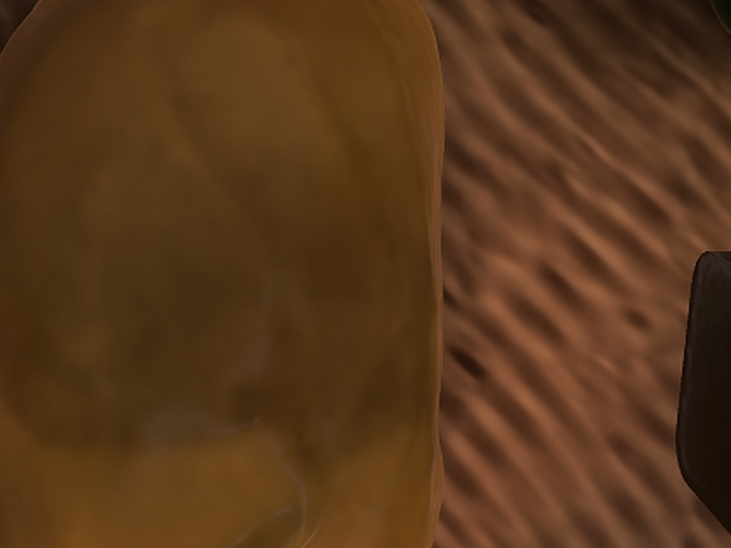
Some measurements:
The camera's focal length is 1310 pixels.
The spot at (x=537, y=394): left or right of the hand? right
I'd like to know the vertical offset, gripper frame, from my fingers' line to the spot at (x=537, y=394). down by 2.0 cm
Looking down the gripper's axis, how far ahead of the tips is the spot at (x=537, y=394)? roughly 3.5 cm
